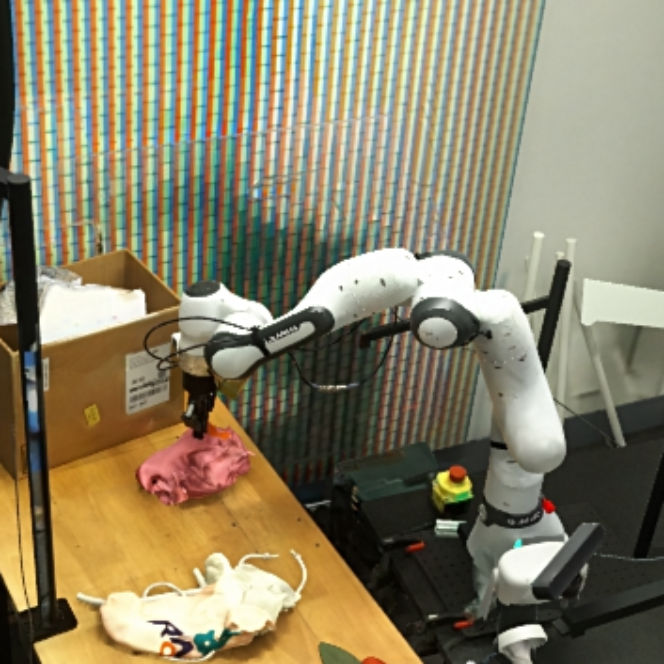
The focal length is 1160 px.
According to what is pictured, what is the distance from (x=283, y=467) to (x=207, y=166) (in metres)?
1.027

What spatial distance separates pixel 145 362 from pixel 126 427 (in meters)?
0.170

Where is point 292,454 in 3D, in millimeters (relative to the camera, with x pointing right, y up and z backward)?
(-115, -357, -3418)

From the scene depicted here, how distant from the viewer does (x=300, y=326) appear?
2086 mm

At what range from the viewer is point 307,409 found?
132.06 inches

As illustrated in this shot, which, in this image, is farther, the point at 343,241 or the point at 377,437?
the point at 377,437

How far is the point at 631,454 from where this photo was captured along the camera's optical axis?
111.52 inches

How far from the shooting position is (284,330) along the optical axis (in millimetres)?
2090

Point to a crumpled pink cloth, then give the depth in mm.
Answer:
(221,465), 2375 mm

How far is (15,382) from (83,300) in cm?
24.9

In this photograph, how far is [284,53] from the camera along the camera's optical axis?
273.2 cm

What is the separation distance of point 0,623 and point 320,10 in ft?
5.293

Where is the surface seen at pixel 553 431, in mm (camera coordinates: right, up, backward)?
(411, -185, -2151)

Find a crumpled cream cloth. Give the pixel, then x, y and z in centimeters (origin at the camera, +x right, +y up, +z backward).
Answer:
[198, 623], at (-23.4, -51.2, -207.1)

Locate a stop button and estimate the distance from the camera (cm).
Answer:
[444, 499], 254.8 cm

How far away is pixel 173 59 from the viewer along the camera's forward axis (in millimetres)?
2610

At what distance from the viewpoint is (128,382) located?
242.3 centimetres

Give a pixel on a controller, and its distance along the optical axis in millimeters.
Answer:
(527, 638), 2117 millimeters

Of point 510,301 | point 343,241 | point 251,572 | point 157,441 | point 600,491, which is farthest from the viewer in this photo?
point 343,241

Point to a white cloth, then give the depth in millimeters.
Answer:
(266, 593), 2095 millimeters

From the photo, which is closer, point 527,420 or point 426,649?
point 527,420

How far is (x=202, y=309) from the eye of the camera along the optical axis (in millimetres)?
2184
